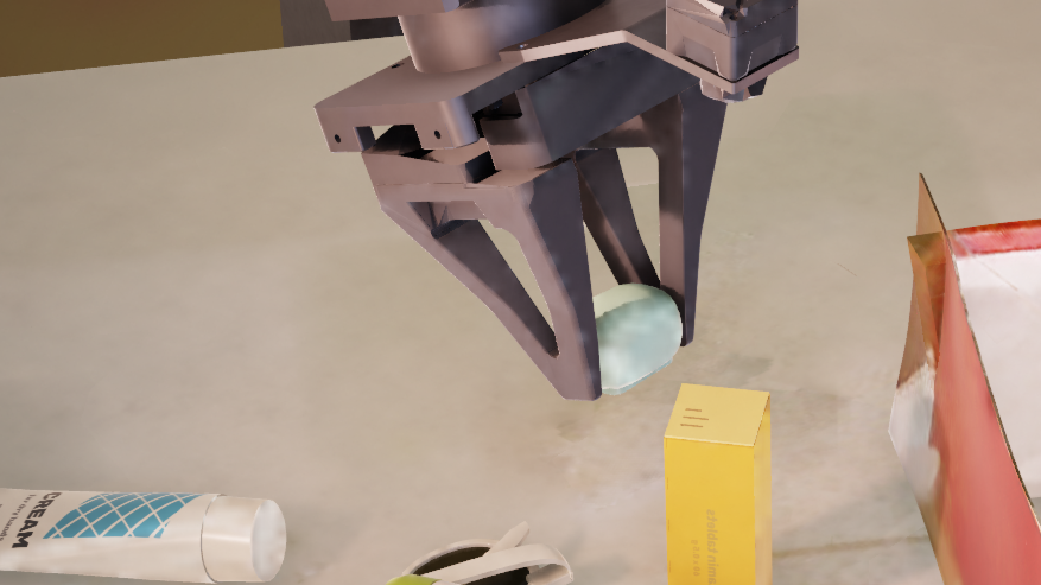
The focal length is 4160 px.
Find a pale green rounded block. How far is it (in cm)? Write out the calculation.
Location: (646, 311)
Opposite edges: (634, 283), (644, 379)
Size in the image = √((644 - 634)² + (379 - 283)²) = 97 px
Real size ≈ 2.7 cm
Distance = focal length × real size / size in the image = 4160 × 2.7 / 97 = 115.8 cm
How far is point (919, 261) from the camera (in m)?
1.31
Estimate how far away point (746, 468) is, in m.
1.27
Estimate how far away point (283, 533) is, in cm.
134.6
